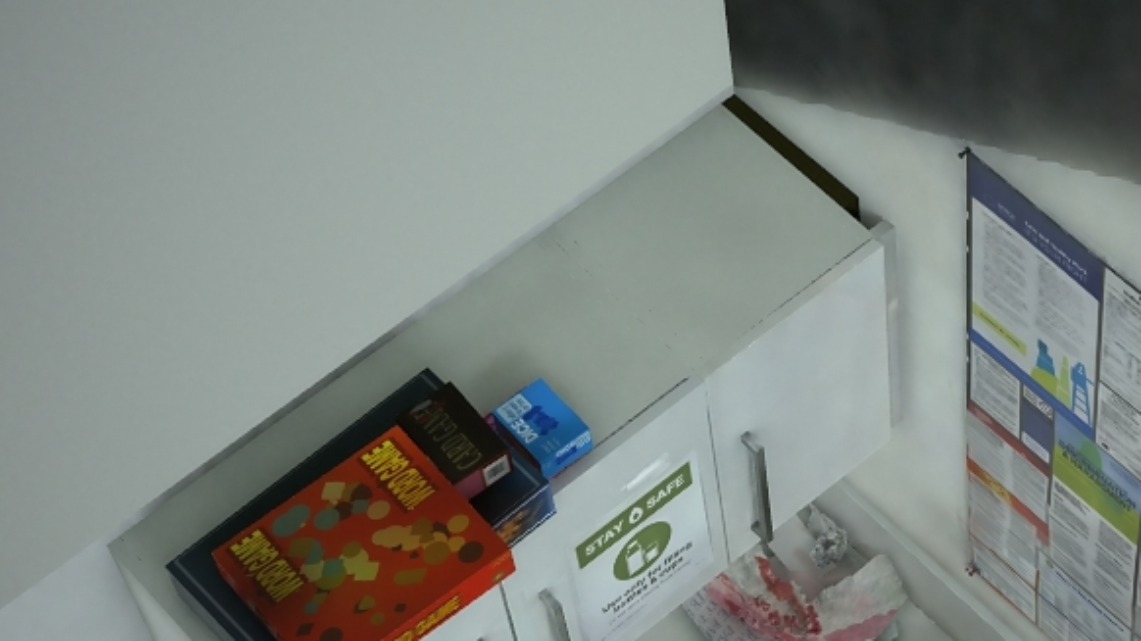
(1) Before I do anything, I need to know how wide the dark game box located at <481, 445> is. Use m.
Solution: 0.08
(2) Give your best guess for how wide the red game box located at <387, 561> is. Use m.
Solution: 0.28
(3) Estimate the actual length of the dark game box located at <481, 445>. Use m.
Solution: 0.13
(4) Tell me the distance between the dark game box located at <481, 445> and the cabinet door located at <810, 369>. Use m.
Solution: 0.54
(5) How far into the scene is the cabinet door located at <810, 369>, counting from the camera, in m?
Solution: 3.84
